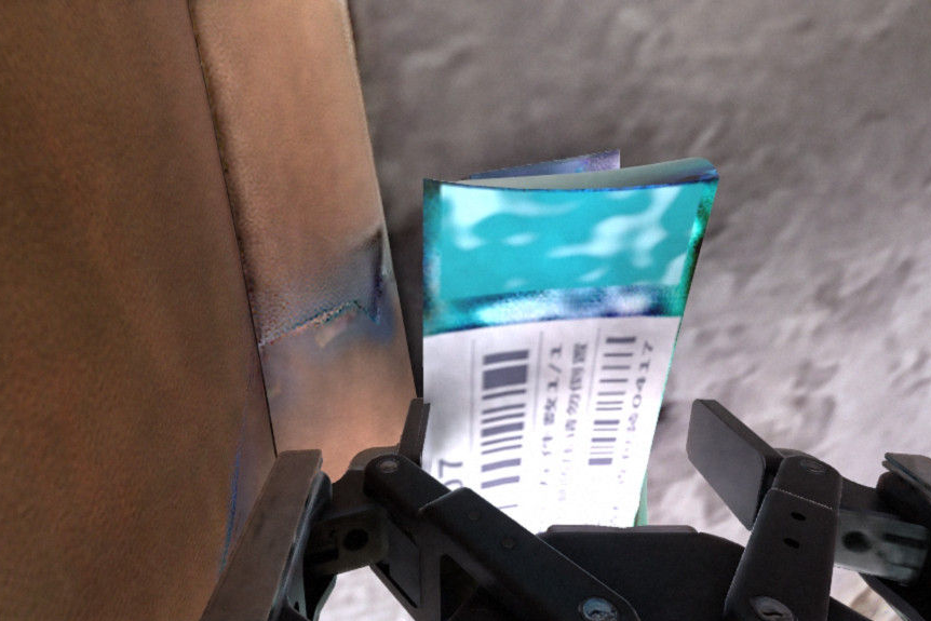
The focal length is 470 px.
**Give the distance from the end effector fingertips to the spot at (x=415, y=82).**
roughly 16.0 cm

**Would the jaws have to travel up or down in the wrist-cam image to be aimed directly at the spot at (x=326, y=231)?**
up

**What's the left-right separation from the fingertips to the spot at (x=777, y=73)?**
13.1 cm to the right

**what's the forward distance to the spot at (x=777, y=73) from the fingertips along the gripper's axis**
roughly 11.1 cm

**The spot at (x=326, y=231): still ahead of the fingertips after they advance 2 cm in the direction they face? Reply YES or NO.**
YES

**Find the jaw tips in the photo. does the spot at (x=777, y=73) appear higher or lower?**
higher

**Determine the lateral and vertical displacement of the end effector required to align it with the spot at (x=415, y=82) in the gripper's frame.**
5.5 cm to the left, then 12.4 cm up

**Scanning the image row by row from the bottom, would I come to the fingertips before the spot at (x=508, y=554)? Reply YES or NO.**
NO

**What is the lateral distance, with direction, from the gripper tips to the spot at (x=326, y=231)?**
8.7 cm to the left

